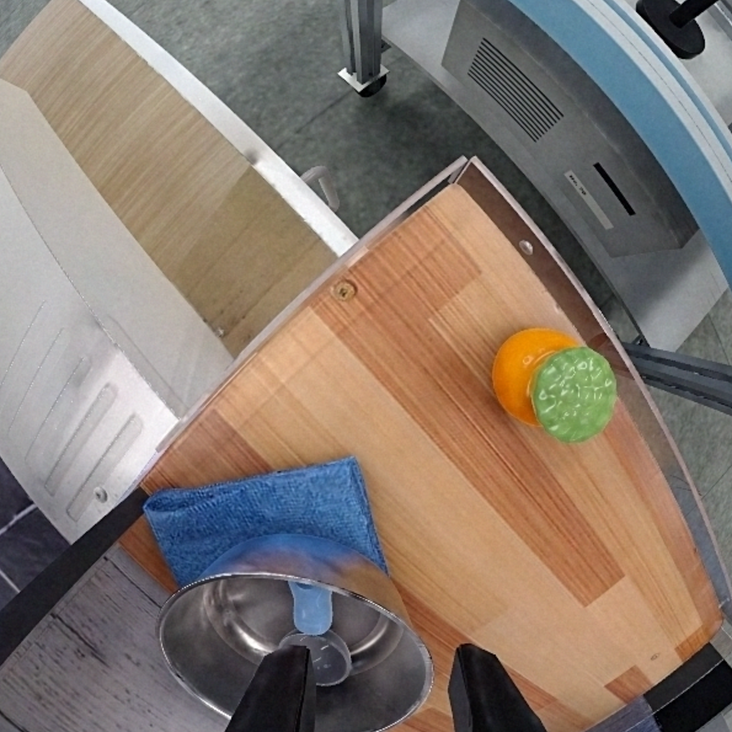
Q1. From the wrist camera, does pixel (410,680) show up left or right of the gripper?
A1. Should be right.

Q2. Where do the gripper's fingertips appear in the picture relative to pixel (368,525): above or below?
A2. In the picture, the gripper's fingertips are below pixel (368,525).

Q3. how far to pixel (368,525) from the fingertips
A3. Roughly 0.08m.

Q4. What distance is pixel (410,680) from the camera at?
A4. Depth: 0.15m.

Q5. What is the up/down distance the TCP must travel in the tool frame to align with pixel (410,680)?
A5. 0.06m down in the wrist view.

